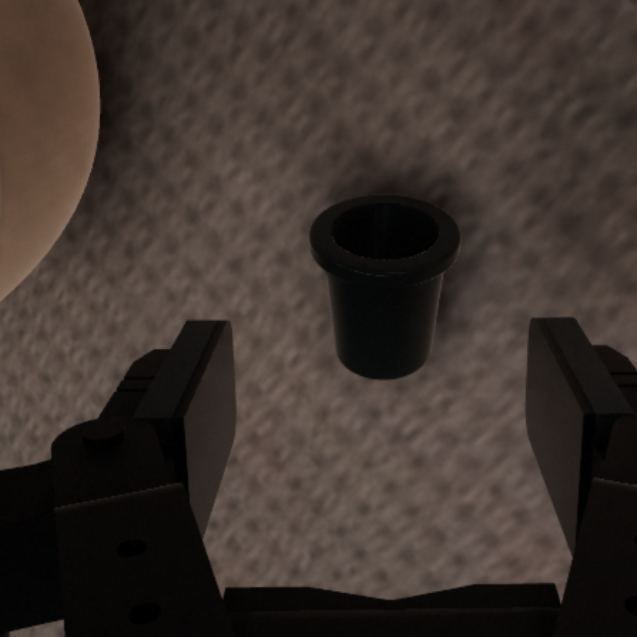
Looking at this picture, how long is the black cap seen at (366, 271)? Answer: 3.7 centimetres
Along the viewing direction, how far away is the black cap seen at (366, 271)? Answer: 16.5 centimetres
